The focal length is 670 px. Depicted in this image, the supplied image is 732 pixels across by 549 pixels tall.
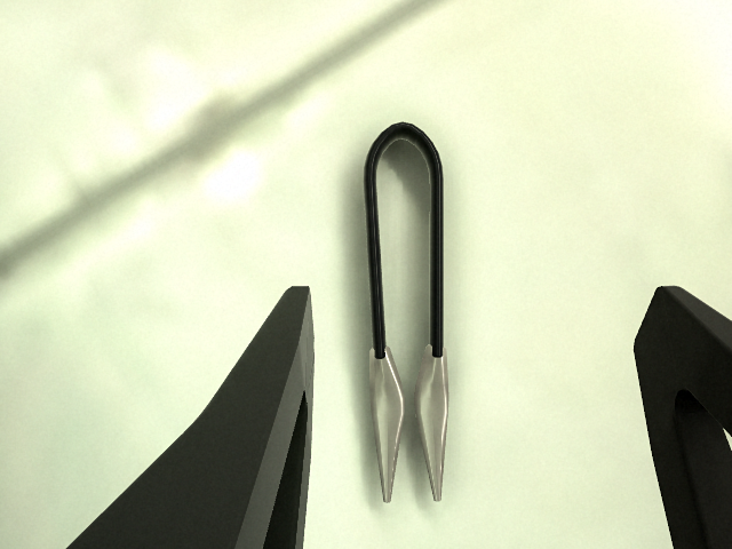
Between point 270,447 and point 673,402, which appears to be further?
point 673,402

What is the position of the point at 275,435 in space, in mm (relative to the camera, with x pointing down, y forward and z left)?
(16, 67, 9)

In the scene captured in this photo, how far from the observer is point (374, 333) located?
0.611 ft

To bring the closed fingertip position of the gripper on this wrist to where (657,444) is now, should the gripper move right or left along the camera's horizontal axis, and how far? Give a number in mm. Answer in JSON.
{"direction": "right", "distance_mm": 25}

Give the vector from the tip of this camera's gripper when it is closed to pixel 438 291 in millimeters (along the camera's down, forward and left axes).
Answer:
(-2, 84, -3)

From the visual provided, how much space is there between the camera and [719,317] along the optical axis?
8.6 centimetres

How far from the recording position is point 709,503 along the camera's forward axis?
0.087 metres

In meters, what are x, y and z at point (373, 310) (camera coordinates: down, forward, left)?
(0.010, 0.187, -0.002)

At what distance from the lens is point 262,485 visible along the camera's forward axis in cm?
6.1

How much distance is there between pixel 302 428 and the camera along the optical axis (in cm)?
9.1

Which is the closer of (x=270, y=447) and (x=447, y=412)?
(x=270, y=447)

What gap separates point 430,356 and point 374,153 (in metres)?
0.059

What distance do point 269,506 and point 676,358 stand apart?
0.193 ft

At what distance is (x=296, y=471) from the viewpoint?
0.089 m

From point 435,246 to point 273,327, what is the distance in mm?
110

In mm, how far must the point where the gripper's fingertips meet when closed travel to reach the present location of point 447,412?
92

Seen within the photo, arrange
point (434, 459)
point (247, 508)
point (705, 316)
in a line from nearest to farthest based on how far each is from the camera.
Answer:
1. point (247, 508)
2. point (705, 316)
3. point (434, 459)

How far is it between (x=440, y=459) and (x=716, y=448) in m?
0.104

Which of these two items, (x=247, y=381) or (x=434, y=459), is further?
(x=434, y=459)

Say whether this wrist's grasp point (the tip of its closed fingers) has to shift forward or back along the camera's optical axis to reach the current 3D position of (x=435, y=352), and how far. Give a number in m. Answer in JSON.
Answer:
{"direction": "forward", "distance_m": 0.083}

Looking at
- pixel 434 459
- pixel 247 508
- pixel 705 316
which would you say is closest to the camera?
pixel 247 508

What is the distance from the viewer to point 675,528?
0.093m

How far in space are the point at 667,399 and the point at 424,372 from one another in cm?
9.7

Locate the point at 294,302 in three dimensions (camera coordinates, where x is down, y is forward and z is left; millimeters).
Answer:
(4, 90, 10)

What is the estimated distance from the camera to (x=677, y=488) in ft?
0.301

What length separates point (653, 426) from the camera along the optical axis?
0.098 metres
